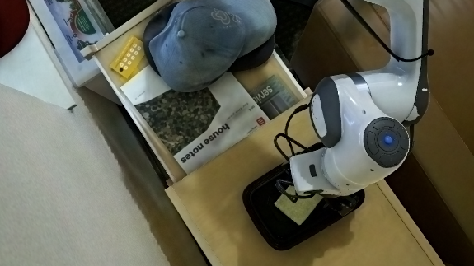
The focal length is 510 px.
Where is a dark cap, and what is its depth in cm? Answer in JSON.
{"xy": [156, 22], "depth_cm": 115.3}
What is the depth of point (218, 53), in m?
1.06
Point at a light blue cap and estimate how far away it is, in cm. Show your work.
Position in the image: (187, 35)
Edge pixels: (184, 0), (234, 61)
Apparent size = sqrt((234 - 184)^2 + (61 - 0)^2) = 79 px
Real size: about 17.3 cm
Depth = focal length * real size / apparent size = 510 * 17.3 / 79 = 111.7 cm
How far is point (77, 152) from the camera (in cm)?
98.1
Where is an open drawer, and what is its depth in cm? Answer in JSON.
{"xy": [104, 56], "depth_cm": 118.5}
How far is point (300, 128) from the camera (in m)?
1.08
